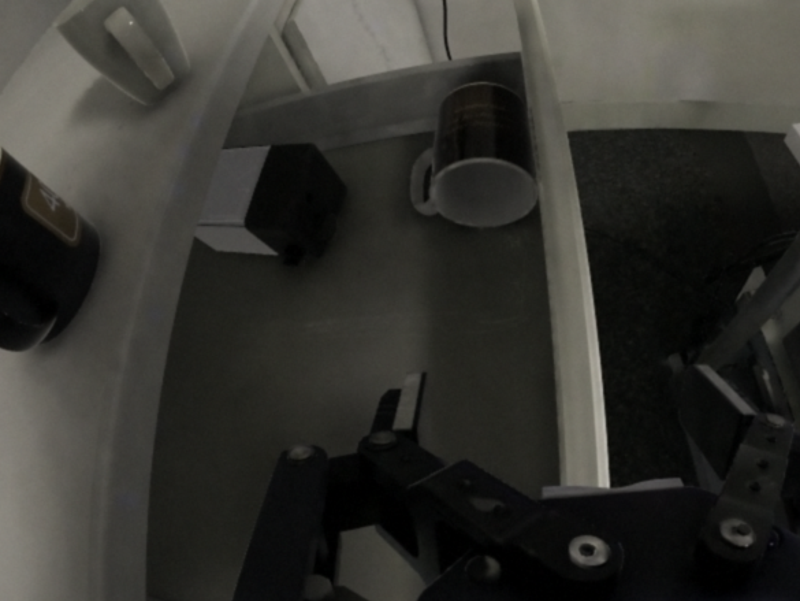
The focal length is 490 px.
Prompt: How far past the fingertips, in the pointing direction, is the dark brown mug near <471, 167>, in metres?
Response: About 0.325 m

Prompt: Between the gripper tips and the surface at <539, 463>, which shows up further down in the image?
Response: The surface at <539, 463>

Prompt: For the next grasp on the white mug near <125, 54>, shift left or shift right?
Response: Left

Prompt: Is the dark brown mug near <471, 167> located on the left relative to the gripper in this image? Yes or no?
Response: Yes

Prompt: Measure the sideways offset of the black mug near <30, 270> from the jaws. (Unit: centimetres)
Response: Left 25.8 cm

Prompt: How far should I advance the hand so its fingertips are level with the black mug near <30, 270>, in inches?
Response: About 1.3 in

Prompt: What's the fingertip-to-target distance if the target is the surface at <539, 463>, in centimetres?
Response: About 19.9 cm

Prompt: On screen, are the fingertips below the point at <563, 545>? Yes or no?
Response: No

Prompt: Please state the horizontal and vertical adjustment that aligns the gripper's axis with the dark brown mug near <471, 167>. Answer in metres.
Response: Left 0.025 m and up 0.065 m

